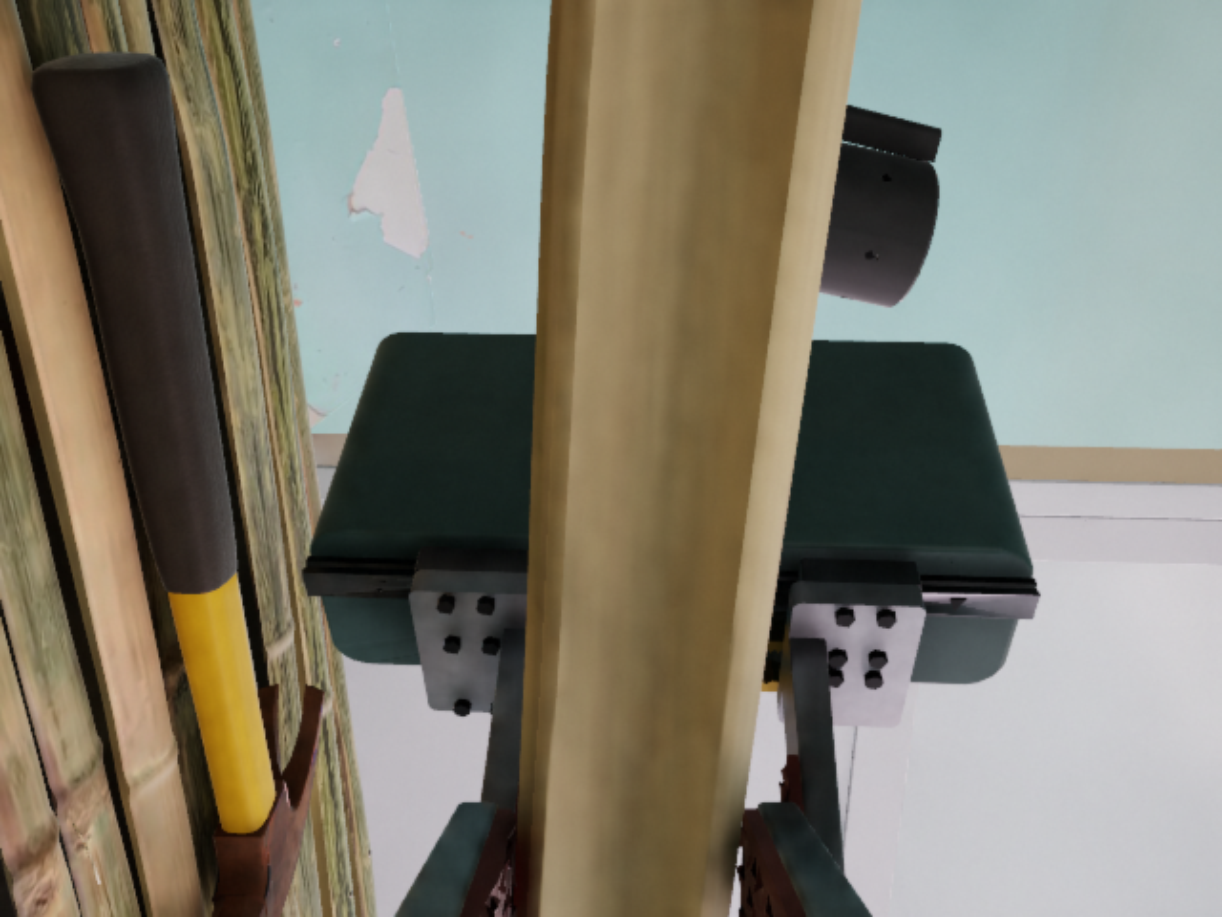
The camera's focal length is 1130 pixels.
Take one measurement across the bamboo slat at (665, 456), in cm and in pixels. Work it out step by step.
Actual size: about 2.8 cm
Edge pixels: (532, 450), (794, 463)
Apparent size = sqrt((794 - 532)^2 + (463 - 450)^2) = 262 px
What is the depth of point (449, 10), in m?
1.070
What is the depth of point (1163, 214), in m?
1.113
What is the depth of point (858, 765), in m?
1.418
